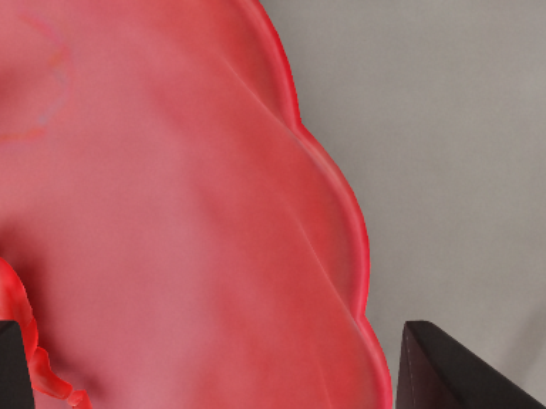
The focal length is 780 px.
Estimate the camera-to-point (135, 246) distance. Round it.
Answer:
The range from the camera to point (135, 246) is 0.18m.
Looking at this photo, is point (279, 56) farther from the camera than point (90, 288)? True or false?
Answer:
False.
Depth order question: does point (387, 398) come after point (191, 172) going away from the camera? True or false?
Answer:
False.
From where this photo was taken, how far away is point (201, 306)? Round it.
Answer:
The depth of point (201, 306) is 0.18m.
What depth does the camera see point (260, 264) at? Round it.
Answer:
Along the camera's viewing axis, point (260, 264) is 0.16m out.
